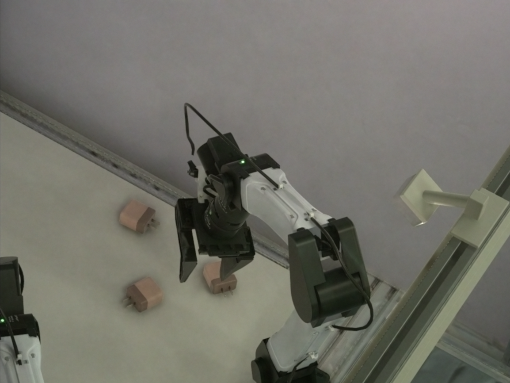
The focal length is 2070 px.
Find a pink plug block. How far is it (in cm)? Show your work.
Location: (132, 218)
Edges: (134, 230), (147, 205)
Span in pixels = sqrt((147 - 134)**2 + (230 - 205)**2) = 28 px
Real span ~ 4.5 cm
Distance from the camera = focal length * real span / span in pixels = 2070 * 4.5 / 28 = 332.7 cm
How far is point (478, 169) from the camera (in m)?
3.049
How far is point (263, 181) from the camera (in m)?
2.923
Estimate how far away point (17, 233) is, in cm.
329.4
